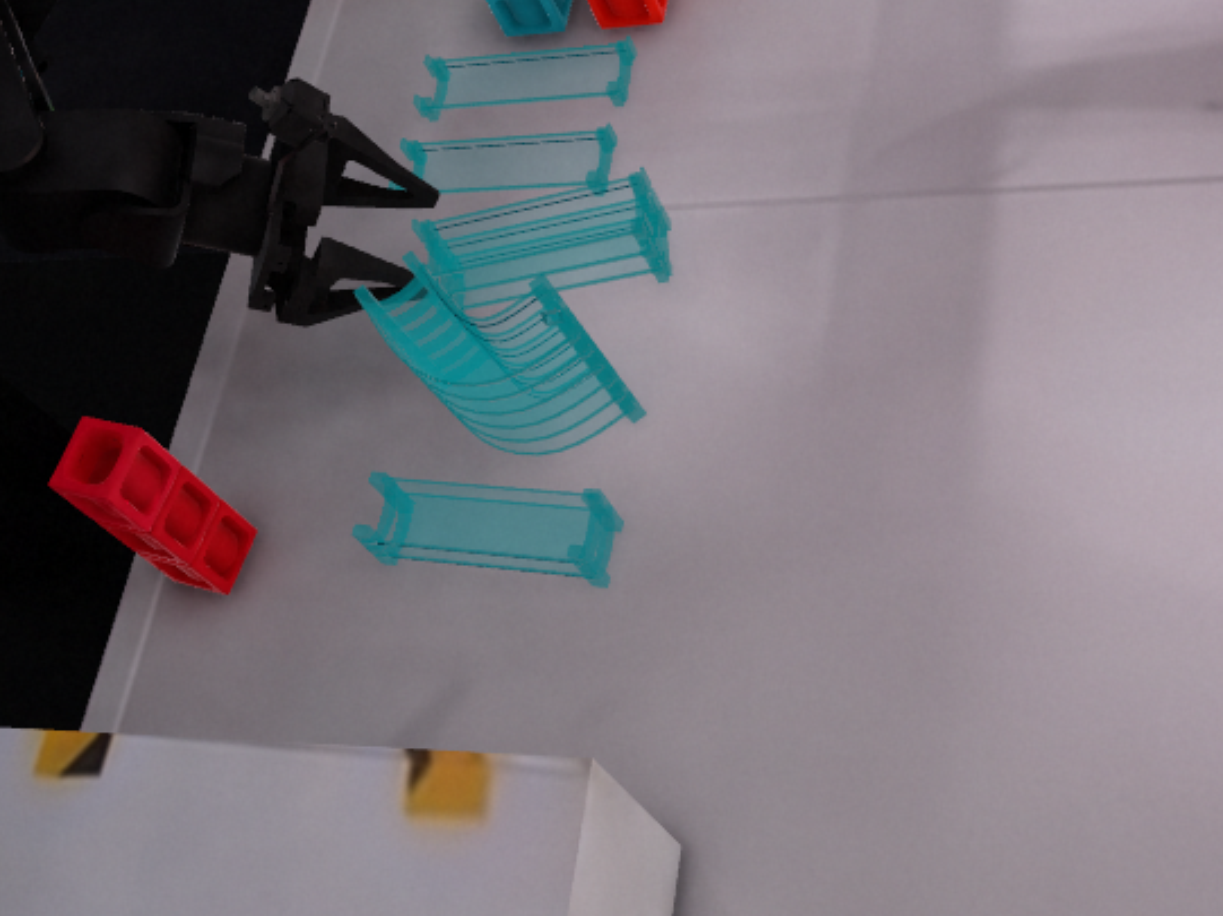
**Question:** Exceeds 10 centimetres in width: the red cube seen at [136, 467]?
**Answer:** nope

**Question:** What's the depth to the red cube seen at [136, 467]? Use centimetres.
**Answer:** 93.5 centimetres

